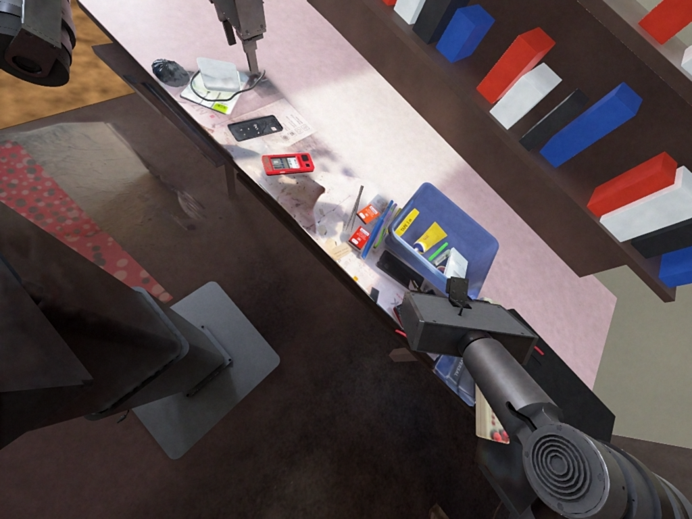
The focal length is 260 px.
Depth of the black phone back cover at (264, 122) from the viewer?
0.630 meters.
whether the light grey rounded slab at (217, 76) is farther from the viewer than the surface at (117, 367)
Yes.
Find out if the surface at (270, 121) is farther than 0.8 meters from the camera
No.
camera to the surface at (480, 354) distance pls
0.277 meters.
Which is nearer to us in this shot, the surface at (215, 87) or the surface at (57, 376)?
The surface at (57, 376).
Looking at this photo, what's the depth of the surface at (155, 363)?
0.396 meters.
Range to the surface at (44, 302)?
0.157 meters.
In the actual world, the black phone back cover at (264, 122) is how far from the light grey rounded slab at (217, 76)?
0.147 meters.
